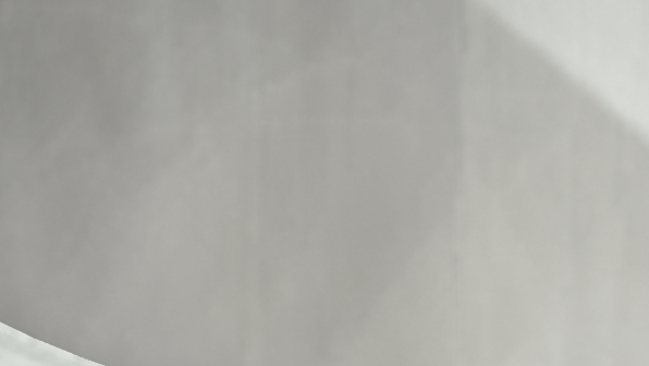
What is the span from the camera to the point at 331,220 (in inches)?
4.77

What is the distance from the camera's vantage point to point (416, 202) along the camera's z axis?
12.2 centimetres

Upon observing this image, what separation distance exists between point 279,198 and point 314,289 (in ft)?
0.04

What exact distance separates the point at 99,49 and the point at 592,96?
1.76 inches

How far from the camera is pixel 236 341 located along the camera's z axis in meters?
0.12

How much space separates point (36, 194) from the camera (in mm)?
97

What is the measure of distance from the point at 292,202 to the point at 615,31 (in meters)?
0.03

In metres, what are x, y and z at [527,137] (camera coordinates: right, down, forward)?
(0.019, -0.004, 0.118)

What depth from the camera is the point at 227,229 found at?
116 millimetres

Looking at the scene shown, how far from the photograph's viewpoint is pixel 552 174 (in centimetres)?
11.9

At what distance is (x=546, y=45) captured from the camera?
0.11 meters

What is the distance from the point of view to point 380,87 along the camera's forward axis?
0.378ft

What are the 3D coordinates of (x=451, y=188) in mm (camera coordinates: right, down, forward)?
(12, 1, 121)

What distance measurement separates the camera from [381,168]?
0.12 metres

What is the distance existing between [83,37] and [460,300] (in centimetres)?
5.0

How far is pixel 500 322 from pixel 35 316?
5.0 cm

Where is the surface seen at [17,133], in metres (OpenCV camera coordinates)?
(-0.023, -0.004, 0.094)
